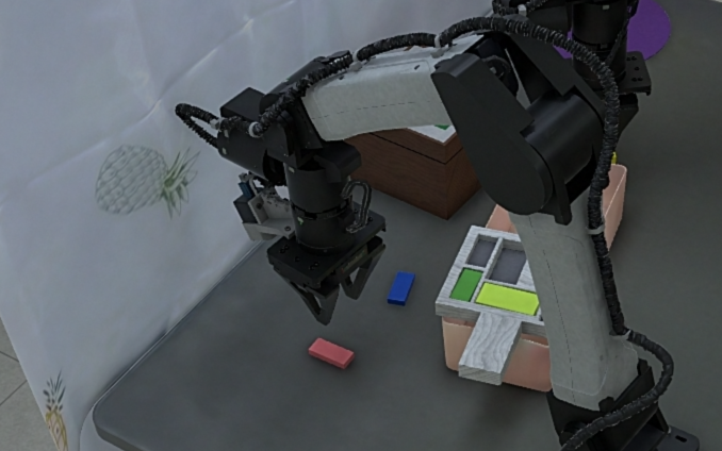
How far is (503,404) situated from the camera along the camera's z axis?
4.552 ft

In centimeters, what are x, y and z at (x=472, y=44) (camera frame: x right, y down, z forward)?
(8.3, -13.5, 107.7)

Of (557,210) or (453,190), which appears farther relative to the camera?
(453,190)

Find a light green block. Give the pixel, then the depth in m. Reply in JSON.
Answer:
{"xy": [489, 297], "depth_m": 1.379}

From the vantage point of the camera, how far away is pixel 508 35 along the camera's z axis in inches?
41.92

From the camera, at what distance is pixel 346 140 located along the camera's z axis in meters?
1.623

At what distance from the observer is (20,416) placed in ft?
7.923

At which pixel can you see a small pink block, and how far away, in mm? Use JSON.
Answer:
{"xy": [322, 351], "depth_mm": 1447}

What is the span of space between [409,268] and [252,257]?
17.3cm

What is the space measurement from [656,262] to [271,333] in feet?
1.356

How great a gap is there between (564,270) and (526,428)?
30.5 cm

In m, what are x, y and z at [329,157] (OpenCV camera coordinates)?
(-0.027, -0.059, 1.252)

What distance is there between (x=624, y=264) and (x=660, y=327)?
98 mm

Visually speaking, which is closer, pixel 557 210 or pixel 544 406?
pixel 557 210

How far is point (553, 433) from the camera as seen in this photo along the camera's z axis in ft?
4.450

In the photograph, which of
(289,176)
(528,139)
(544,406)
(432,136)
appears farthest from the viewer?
(432,136)

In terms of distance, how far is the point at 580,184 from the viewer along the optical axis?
3.569ft

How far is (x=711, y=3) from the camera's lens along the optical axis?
1875 millimetres

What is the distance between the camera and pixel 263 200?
138.5 centimetres

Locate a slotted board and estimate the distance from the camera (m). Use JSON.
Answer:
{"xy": [488, 347], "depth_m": 1.329}
